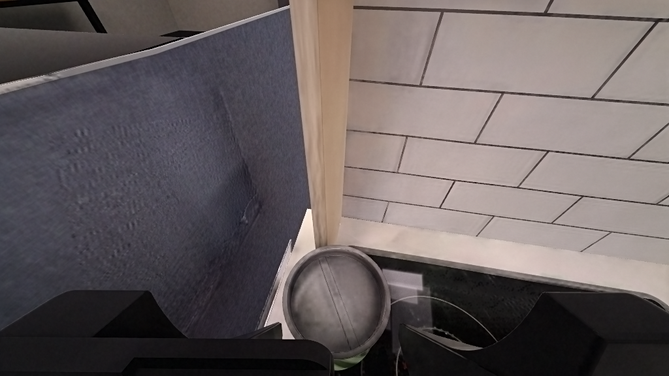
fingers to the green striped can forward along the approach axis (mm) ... 7
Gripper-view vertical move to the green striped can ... up
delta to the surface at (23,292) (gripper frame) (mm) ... left 213, then up 16, then forward 10
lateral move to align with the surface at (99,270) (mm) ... left 206
